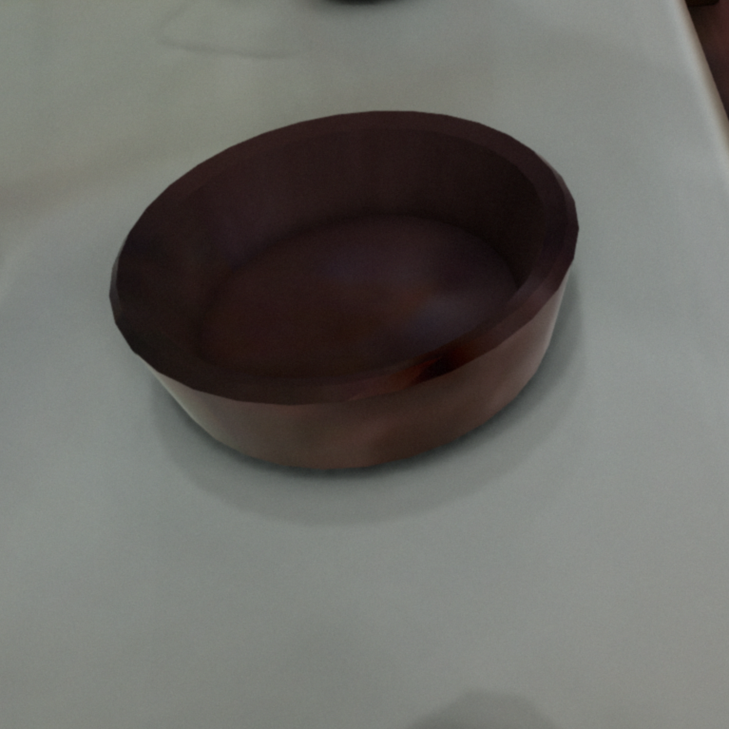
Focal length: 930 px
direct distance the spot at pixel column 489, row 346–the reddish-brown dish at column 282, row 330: 0.056m
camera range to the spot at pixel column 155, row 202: 0.195m
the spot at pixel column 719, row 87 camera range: 1.084m
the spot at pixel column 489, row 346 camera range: 0.150m
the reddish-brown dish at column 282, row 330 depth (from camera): 0.191m
